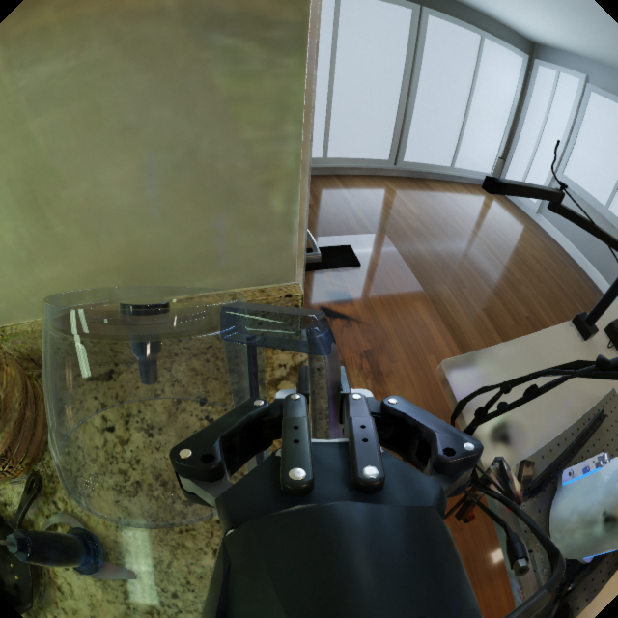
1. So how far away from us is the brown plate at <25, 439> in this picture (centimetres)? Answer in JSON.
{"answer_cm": 23}
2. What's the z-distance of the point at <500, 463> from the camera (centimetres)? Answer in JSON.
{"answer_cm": 28}
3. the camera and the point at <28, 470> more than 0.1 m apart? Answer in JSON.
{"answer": true}
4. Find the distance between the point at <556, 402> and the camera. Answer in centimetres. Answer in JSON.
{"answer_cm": 40}
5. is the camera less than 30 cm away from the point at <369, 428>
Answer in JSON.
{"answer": true}
